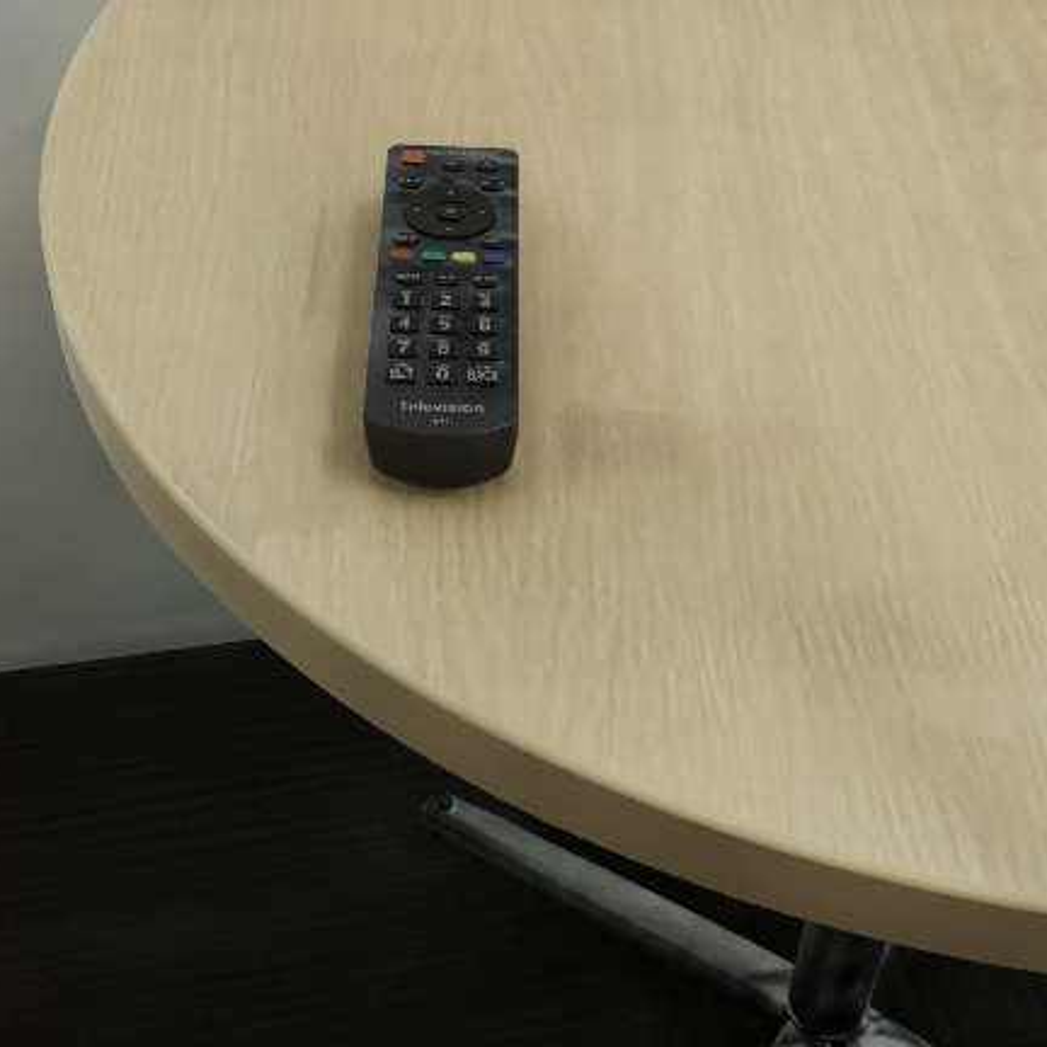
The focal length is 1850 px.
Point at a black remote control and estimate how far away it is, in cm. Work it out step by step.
Pixel: (447, 405)
Opposite edges: (371, 316), (518, 316)
Span in the image = 518 − 371 = 147 px
Actual span ≈ 4.6 cm
Depth = focal length × actual span ÷ span in the image = 1850 × 4.6 ÷ 147 = 57.9 cm
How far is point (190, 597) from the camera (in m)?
1.391
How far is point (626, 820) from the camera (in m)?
0.491
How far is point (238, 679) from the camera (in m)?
1.409
